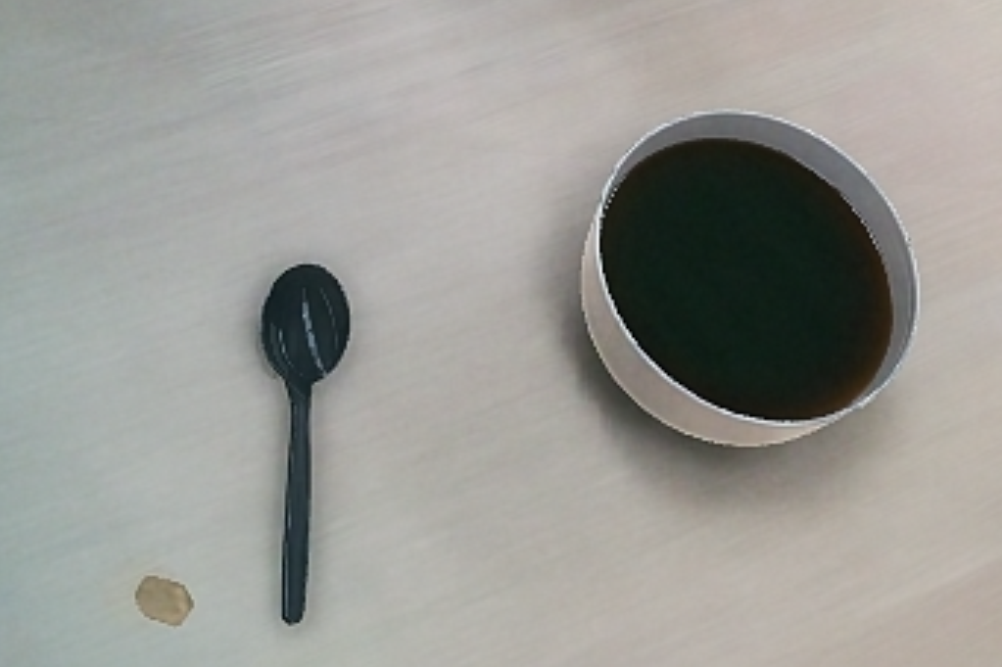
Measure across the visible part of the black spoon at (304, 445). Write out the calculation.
Real span ≈ 11.5 cm
Endpoints: (304, 264), (304, 610)
Apparent span = 610 − 264 = 346 px
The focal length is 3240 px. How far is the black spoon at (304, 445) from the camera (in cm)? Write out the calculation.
Depth = focal length × real span ÷ apparent span = 3240 × 11.5 ÷ 346 = 107.7 cm
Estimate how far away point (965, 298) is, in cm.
117.5
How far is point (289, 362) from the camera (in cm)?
104.8
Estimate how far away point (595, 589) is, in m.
1.06
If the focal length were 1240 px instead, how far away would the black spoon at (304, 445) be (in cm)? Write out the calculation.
Depth = focal length × real span ÷ apparent span = 1240 × 11.5 ÷ 346 = 41.2 cm
